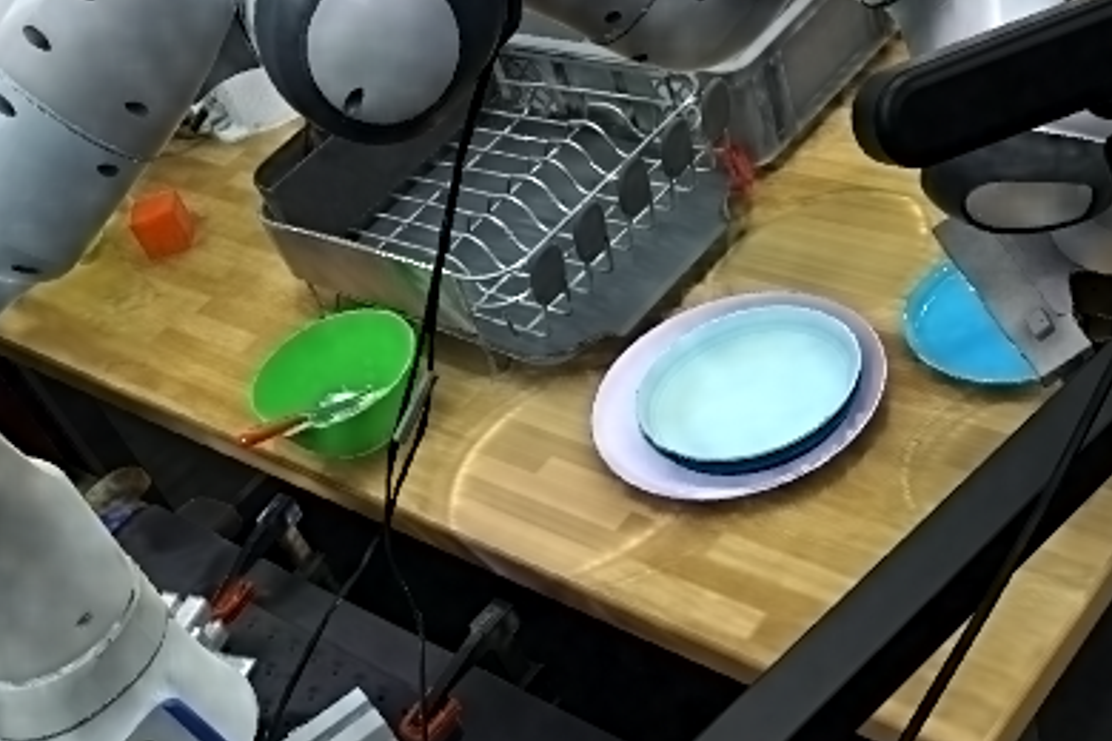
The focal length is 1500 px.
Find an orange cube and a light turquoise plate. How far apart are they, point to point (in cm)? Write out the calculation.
Orange cube: at (166, 229), depth ~ 167.7 cm
Light turquoise plate: at (717, 408), depth ~ 122.2 cm
Offset across the image ~ 62.4 cm
Depth offset = 167.7 - 122.2 = 45.5 cm
Straight-line distance = sqrt(offset across the image**2 + depth offset**2) = sqrt(62.4**2 + 45.5**2) = 77.2 cm
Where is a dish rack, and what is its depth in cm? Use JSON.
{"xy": [585, 206], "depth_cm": 125.4}
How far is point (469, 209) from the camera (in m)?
1.508
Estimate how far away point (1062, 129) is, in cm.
83.6
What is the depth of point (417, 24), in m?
0.650
